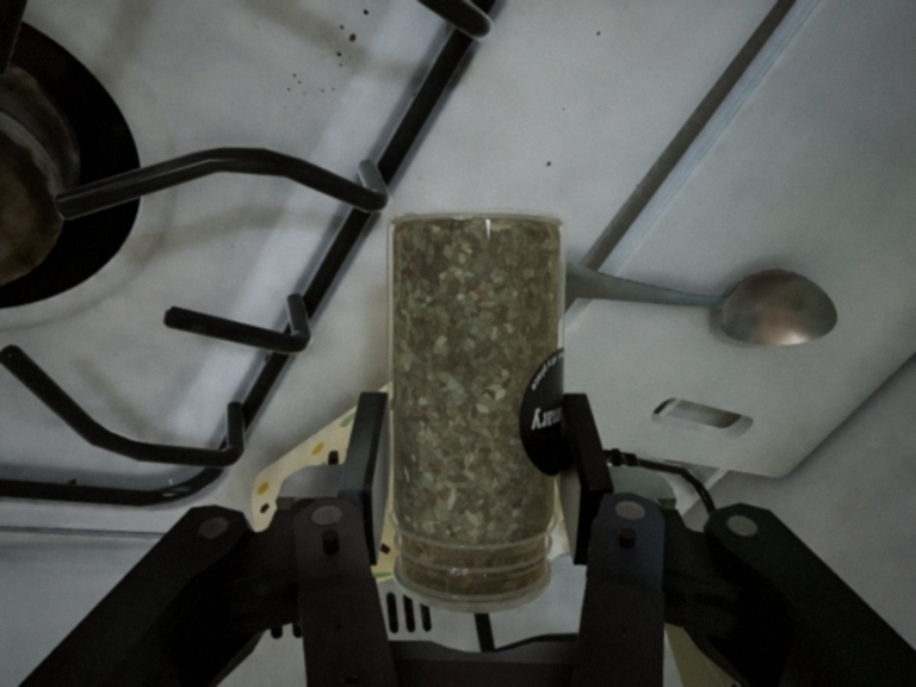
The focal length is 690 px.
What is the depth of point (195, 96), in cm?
21.8
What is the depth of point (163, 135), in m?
0.22
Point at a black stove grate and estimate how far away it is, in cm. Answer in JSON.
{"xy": [471, 13], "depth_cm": 18.2}
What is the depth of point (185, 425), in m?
0.29
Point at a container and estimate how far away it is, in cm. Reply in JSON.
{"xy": [453, 445], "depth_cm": 14.6}
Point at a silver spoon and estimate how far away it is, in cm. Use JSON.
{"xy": [757, 298], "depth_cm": 34.2}
